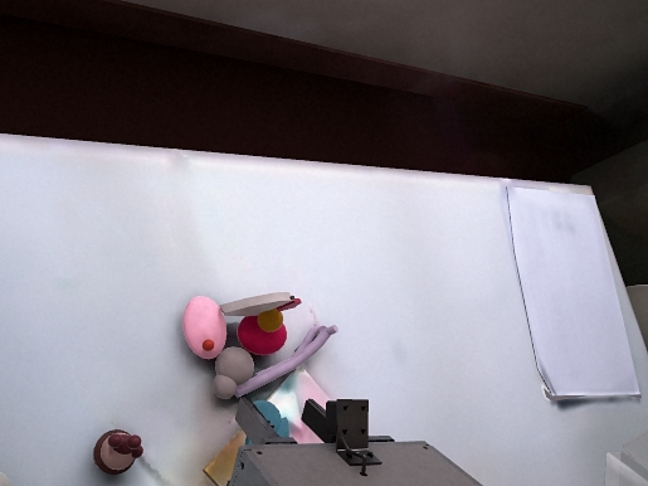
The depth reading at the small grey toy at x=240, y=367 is 0.530 m.
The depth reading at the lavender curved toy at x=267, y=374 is 0.552 m.
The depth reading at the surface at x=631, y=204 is 2.160 m.
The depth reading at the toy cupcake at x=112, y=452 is 0.441 m.
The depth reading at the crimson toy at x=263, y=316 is 0.544 m.
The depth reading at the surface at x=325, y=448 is 0.433 m.
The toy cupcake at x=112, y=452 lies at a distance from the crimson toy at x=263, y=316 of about 0.166 m.
